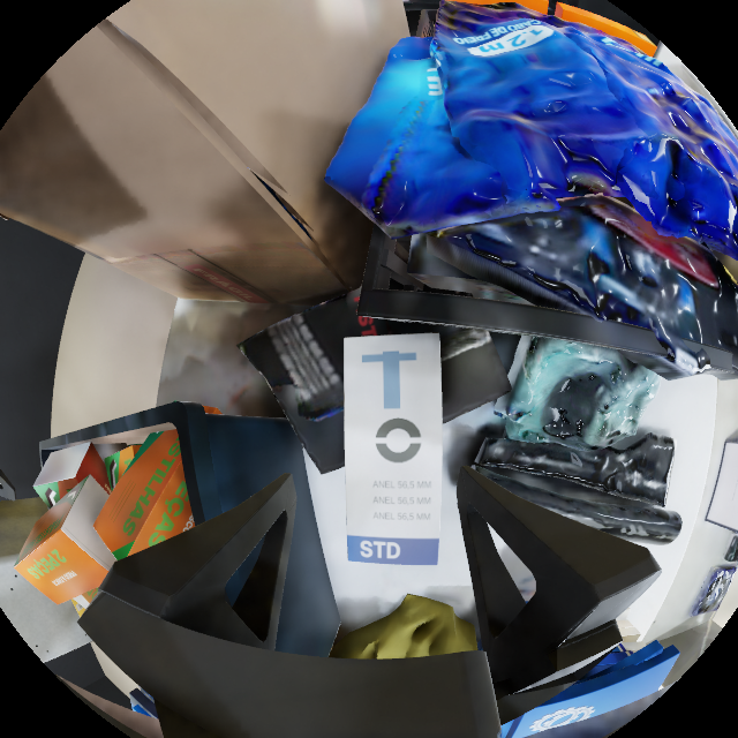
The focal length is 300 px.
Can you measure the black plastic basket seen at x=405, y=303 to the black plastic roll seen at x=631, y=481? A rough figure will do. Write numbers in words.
nine inches
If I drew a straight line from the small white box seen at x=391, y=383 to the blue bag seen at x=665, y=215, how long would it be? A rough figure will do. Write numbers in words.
six inches
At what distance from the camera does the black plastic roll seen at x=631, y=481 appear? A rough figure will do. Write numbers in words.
six inches
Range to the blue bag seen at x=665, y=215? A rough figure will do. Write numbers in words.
three inches
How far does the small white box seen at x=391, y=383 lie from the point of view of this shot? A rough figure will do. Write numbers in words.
six inches
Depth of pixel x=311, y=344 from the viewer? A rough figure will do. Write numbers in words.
seven inches
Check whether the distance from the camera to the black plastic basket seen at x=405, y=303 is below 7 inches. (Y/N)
Y
